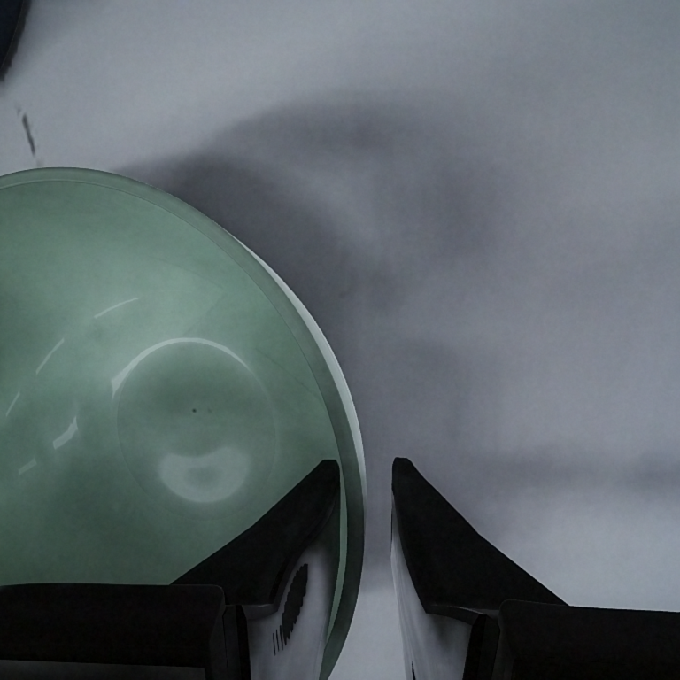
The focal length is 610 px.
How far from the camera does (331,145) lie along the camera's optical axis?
0.533 ft

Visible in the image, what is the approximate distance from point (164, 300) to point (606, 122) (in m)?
0.122

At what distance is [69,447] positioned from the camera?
187 millimetres

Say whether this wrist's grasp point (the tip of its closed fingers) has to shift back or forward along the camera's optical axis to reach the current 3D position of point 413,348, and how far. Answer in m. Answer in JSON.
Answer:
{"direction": "forward", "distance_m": 0.030}

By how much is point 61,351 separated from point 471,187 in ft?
0.412

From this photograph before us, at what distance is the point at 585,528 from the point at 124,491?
0.131 meters

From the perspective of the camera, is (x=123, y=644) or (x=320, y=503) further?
(x=320, y=503)

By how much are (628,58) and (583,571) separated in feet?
0.400

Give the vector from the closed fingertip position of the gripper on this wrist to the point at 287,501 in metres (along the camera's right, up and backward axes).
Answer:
(-0.015, 0.003, 0.027)

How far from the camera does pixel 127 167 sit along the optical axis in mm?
184

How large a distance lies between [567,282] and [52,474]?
15.7cm

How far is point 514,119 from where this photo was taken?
147mm

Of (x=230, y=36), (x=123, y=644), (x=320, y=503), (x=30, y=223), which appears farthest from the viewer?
(x=230, y=36)

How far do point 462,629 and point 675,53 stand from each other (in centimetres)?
13.3

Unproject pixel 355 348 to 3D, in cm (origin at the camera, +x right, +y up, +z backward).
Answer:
(0.4, -0.2, -16.6)

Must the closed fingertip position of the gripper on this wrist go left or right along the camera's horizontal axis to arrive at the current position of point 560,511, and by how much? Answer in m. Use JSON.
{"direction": "right", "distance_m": 0.049}

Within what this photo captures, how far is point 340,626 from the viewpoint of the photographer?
0.111m

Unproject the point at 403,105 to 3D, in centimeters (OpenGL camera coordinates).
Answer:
(1.6, 6.0, -15.5)

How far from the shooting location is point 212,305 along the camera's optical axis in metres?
0.168

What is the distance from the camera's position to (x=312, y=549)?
90 mm

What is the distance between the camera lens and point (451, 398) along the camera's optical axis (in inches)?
6.24

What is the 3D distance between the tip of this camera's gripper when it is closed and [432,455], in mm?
36

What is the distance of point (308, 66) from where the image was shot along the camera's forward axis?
0.533 ft

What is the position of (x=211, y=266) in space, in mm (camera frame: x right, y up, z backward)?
(-33, 19, -158)

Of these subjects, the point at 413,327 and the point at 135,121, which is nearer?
the point at 413,327

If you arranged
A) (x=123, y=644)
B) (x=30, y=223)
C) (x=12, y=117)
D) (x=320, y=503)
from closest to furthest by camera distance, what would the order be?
1. (x=123, y=644)
2. (x=320, y=503)
3. (x=30, y=223)
4. (x=12, y=117)
